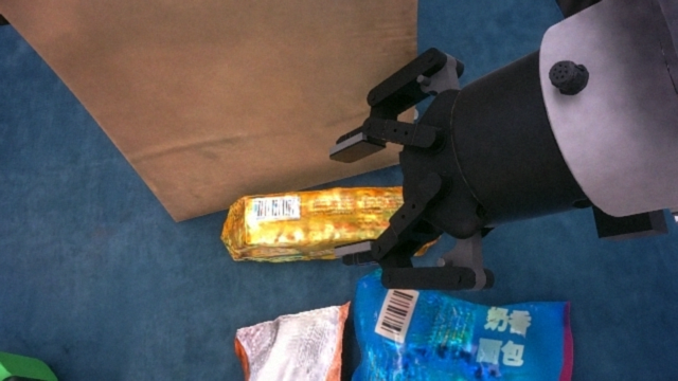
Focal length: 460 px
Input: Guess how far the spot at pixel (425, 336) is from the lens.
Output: 12.5in
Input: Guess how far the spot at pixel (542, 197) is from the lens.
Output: 7.8in
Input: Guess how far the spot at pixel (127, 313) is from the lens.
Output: 15.3in
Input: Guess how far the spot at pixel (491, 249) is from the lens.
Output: 15.6in
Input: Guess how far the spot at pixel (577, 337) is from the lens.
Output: 14.2in
